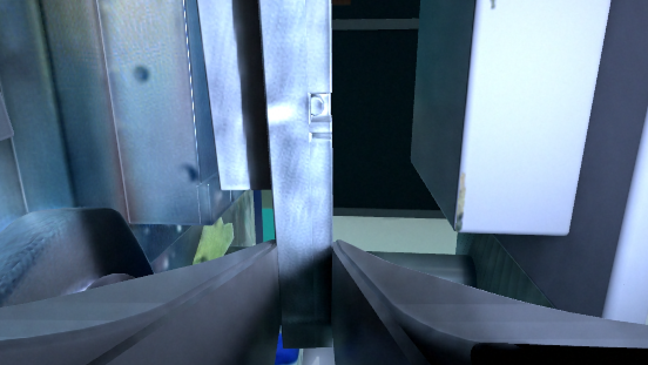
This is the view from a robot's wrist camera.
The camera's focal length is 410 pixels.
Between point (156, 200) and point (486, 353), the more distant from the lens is point (156, 200).
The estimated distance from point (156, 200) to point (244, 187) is 8.8 cm.
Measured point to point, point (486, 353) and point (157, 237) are 17.2 cm apart.
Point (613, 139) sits 12.1 cm from the camera.
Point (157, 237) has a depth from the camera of 17.9 cm.
